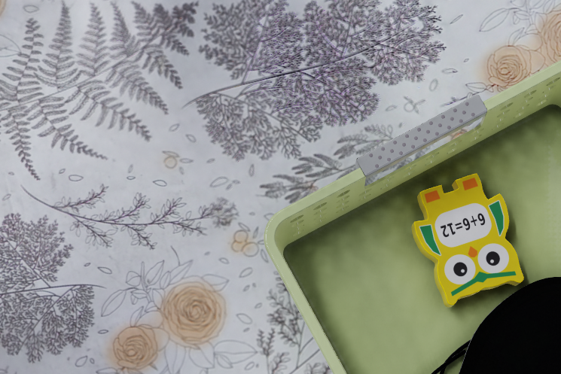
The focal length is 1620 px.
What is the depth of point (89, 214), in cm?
98.6
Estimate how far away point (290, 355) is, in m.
0.972
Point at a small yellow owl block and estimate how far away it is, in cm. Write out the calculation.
Pixel: (470, 264)
Opposite edges: (450, 191), (482, 290)
Apparent span = sqrt((482 - 450)^2 + (290 - 191)^2) = 104 px
Physical span: about 6.1 cm
Distance = focal length * physical span / apparent span = 1620 * 6.1 / 104 = 95.0 cm
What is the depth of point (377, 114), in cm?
98.2
